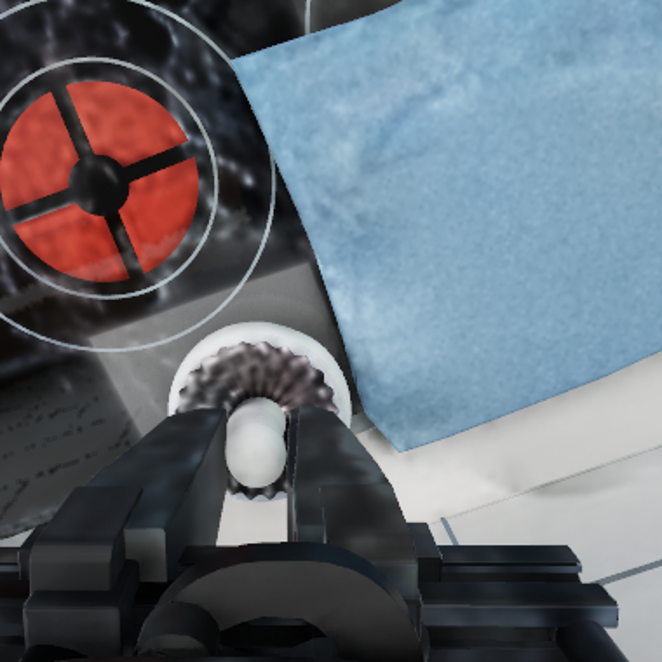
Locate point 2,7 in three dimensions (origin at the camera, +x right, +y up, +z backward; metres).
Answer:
(-0.081, 0.080, -0.105)

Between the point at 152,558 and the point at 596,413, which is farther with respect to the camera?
the point at 596,413

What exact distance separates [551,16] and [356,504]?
11.7cm

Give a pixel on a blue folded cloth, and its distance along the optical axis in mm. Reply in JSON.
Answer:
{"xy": [580, 232], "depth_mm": 129}

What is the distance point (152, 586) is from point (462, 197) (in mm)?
104

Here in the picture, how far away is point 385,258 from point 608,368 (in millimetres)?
67

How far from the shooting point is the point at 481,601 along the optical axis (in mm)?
68

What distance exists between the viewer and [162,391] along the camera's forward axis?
136mm

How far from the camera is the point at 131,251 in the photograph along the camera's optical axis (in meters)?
0.12

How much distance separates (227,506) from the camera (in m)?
0.15

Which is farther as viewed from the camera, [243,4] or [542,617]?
[243,4]

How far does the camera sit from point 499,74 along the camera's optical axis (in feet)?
0.38

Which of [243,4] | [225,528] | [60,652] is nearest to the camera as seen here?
[60,652]

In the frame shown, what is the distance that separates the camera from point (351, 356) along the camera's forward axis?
13.2 centimetres

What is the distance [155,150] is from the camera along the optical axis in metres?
0.12

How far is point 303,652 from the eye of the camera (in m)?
0.06

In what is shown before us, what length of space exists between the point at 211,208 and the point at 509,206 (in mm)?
76

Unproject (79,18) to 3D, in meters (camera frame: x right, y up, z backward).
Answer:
(-0.063, 0.078, -0.107)
